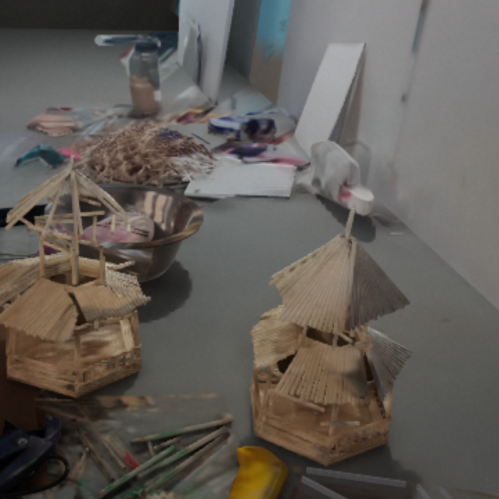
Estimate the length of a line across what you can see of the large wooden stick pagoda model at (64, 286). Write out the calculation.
Physical size: about 27.3 cm
Opposite edges: (29, 192), (101, 386)
Size in pixels = sqrt((101 - 29)^2 + (386 - 192)^2) = 207 px
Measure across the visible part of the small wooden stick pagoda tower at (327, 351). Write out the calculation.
Physical size: about 26.6 cm
Opposite edges: (300, 454), (358, 241)
Size in pixels = sqrt((358 - 300)^2 + (454 - 241)^2) = 221 px
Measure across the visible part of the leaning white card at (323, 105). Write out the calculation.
Physical size: about 28.9 cm
Opposite edges: (305, 152), (347, 43)
Size in pixels = sqrt((347 - 305)^2 + (152 - 43)^2) = 117 px
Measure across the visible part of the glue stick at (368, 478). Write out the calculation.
Physical size: about 11.3 cm
Opposite edges: (306, 470), (405, 484)
Size in pixels = sqrt((405 - 306)^2 + (484 - 470)^2) = 100 px
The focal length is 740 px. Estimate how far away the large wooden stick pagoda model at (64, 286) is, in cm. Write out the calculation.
Distance = focal length * physical size / size in pixels = 740 * 27.3 / 207 = 97.6 cm
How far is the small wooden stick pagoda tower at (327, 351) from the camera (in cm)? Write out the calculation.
Distance = focal length * physical size / size in pixels = 740 * 26.6 / 221 = 89.1 cm
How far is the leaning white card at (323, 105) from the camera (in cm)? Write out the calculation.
Distance = focal length * physical size / size in pixels = 740 * 28.9 / 117 = 182.8 cm
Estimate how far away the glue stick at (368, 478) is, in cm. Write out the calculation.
Distance = focal length * physical size / size in pixels = 740 * 11.3 / 100 = 83.6 cm
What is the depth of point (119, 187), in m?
1.37
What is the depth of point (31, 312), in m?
0.94
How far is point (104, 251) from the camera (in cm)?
118.0
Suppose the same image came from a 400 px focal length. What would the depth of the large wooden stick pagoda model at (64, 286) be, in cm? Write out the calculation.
Distance = focal length * physical size / size in pixels = 400 * 27.3 / 207 = 52.8 cm
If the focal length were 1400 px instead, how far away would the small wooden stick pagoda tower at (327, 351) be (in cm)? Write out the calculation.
Distance = focal length * physical size / size in pixels = 1400 * 26.6 / 221 = 168.5 cm
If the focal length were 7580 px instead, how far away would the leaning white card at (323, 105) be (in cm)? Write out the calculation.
Distance = focal length * physical size / size in pixels = 7580 * 28.9 / 117 = 1872.3 cm
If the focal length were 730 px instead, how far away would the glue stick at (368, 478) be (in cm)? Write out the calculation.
Distance = focal length * physical size / size in pixels = 730 * 11.3 / 100 = 82.5 cm
